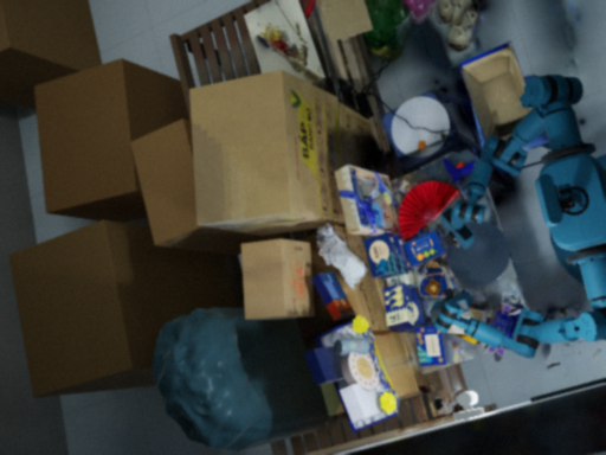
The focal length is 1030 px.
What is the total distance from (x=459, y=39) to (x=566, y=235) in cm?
165.6

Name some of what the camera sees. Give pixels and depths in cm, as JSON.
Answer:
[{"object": "blue box", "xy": [437, 339], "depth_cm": 391.0}, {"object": "red paper fan", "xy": [418, 205], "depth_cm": 405.1}, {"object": "carton", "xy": [284, 286], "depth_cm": 369.2}]

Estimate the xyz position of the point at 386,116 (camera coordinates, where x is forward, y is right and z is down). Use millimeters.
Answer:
(4287, 348, -462)

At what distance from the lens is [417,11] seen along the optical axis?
468.8cm

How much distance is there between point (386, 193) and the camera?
406.4cm

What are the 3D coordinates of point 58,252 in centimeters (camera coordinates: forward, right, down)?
(436.8, -104.0, 10.8)

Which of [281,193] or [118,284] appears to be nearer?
[281,193]

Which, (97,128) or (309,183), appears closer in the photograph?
(309,183)

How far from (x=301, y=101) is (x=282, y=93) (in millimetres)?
144

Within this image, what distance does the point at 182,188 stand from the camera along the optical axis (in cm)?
403.2

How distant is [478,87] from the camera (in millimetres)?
4093

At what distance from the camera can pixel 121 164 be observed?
471.7 centimetres

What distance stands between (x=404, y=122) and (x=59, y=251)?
5.094ft

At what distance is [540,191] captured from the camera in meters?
3.107

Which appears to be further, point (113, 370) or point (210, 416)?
point (113, 370)

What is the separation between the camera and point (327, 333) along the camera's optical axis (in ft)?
11.976

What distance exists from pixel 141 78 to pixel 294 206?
1.579 meters

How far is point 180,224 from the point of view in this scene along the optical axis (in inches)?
158.39
